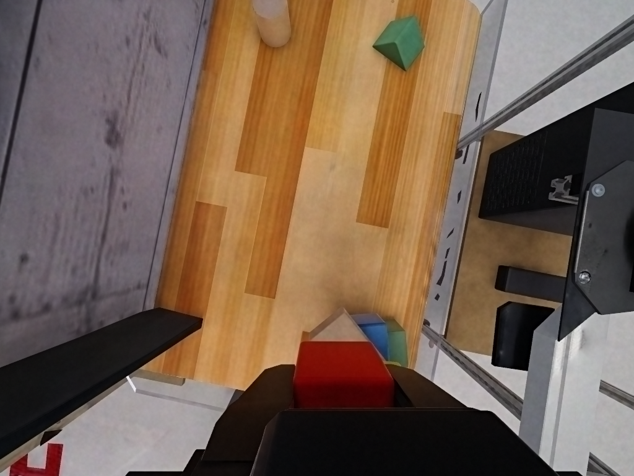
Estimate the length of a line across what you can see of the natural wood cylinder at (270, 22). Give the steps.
True size ≈ 2.8 cm
Edges: (257, 24), (289, 20)
Apparent size = √((289 - 257)² + (24 - 20)²) = 32 px
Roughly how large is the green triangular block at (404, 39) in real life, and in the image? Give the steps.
True size ≈ 3.9 cm
Edges: (386, 26), (420, 51)
Apparent size = √((420 - 386)² + (51 - 26)²) = 42 px
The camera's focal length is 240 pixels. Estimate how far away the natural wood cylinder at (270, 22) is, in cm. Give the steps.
Distance = focal length · true size / apparent size = 240 · 2.8 / 32 = 21.0 cm
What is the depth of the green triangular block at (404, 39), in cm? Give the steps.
Distance = focal length · true size / apparent size = 240 · 3.9 / 42 = 22.3 cm
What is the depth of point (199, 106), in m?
0.225
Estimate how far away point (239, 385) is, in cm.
22.3
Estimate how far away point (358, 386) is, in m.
0.070
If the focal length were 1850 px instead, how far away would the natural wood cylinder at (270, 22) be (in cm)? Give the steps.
Distance = focal length · true size / apparent size = 1850 · 2.8 / 32 = 161.9 cm
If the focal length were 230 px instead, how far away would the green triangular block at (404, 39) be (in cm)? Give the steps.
Distance = focal length · true size / apparent size = 230 · 3.9 / 42 = 21.4 cm
